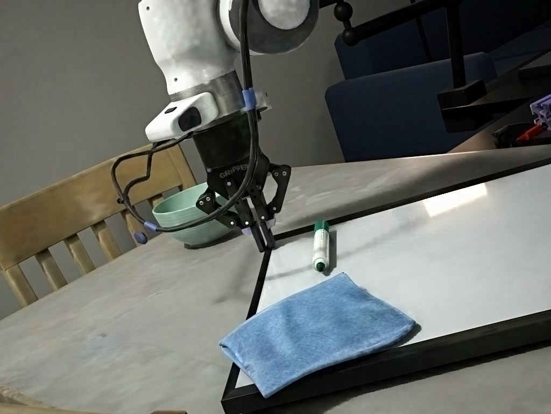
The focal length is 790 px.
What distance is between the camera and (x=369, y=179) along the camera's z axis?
1.304 m

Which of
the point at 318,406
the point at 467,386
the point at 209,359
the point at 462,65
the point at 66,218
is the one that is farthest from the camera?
the point at 462,65

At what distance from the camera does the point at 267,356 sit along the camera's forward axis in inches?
27.17

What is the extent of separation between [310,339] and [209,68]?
1.292 feet

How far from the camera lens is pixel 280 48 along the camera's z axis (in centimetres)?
89.8

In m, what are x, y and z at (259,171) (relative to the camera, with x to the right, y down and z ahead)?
(-0.020, -0.044, 0.996)

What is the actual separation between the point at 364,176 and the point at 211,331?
1.726 feet

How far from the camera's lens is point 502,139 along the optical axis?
4.055ft

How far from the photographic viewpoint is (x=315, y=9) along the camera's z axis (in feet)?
2.949

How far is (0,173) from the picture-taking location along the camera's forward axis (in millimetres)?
2742

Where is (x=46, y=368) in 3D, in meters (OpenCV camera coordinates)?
(-0.279, 0.197, 0.967)

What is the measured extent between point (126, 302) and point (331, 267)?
0.355m

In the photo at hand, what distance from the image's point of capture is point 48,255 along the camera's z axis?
1434mm

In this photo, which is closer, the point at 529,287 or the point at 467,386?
the point at 467,386

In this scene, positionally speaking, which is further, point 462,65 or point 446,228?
point 462,65

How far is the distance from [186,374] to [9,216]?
28.28 inches

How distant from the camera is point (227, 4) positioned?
91.6 centimetres
